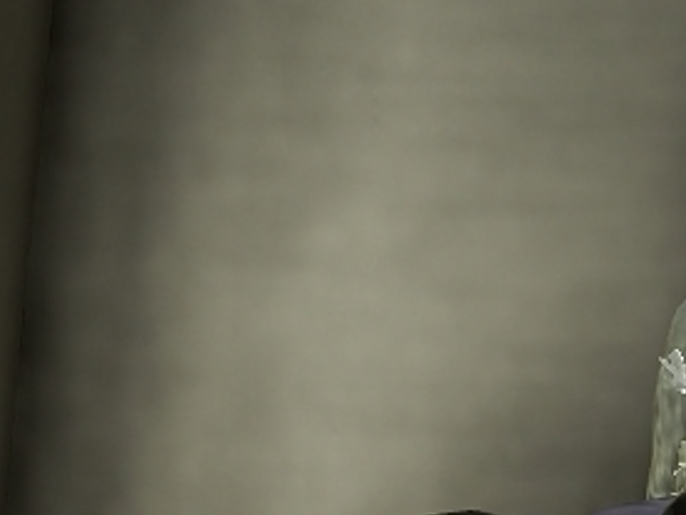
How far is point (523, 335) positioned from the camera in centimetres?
26.6

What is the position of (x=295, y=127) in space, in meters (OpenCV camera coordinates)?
(-0.007, -0.020, 0.262)

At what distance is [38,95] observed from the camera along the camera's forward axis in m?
0.26

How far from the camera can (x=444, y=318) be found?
0.876 ft

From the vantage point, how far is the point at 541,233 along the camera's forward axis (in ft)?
0.86

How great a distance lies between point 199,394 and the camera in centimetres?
27.5

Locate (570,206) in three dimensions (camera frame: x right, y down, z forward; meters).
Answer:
(0.034, -0.008, 0.260)

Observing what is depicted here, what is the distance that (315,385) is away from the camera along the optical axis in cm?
27.3

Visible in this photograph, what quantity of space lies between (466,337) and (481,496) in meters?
0.03

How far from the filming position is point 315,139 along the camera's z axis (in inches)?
10.30

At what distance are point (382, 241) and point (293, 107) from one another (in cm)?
2.5

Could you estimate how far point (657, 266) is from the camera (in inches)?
10.27

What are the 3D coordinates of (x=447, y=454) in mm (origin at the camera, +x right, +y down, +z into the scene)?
(17, 31, 273)

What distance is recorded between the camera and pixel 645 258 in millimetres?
261
